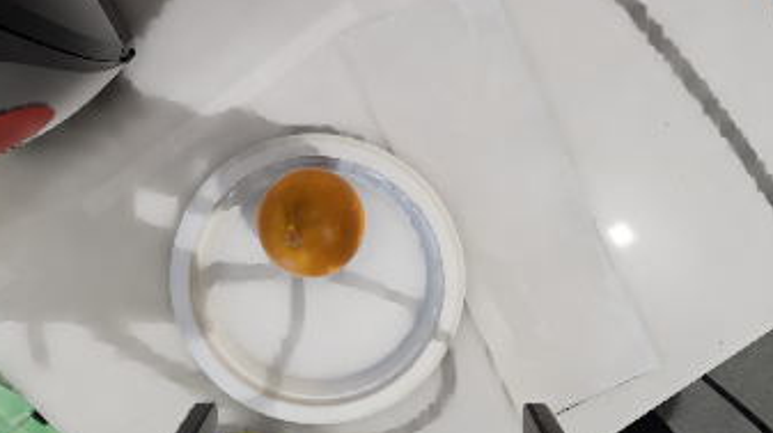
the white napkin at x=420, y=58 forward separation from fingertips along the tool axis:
0.122 meters
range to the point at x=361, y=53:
0.282 meters
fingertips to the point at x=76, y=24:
0.180 meters
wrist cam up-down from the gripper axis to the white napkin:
0.121 meters up
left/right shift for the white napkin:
0.025 meters right
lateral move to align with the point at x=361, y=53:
0.006 meters left
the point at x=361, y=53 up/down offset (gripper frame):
0.123 meters up
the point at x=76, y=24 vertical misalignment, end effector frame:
0.127 meters up
